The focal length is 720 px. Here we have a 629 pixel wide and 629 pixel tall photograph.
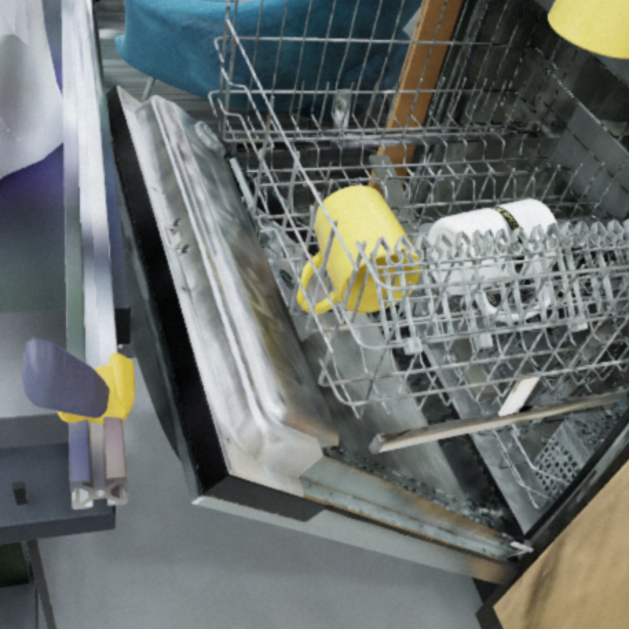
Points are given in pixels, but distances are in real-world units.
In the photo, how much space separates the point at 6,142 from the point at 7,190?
0.032 metres

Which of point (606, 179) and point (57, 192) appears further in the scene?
point (606, 179)

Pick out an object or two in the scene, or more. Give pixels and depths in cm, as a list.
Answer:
- dishwasher rack (617,180): 93.3 cm
- yellow mug (591,13): 55.7 cm

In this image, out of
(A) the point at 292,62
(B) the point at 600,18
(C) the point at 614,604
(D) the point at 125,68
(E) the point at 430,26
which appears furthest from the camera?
(D) the point at 125,68

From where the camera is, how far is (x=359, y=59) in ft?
4.900

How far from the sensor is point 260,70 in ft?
4.472

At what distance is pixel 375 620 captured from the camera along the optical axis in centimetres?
113.8

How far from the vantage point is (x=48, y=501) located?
368mm

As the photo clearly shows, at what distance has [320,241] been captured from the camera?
0.730m

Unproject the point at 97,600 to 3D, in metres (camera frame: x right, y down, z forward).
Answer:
(-0.329, 0.433, 1.074)

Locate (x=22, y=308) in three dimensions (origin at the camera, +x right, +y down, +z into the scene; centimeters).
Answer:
(-16.9, -0.3, 41.5)

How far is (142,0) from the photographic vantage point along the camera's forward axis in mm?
1316

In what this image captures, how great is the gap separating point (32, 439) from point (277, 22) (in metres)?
1.026

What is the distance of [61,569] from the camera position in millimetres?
1097

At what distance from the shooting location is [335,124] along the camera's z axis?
40.69 inches

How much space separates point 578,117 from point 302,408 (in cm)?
60.5

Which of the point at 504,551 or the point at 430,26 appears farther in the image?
the point at 430,26

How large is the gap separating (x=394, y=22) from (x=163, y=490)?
39.28 inches
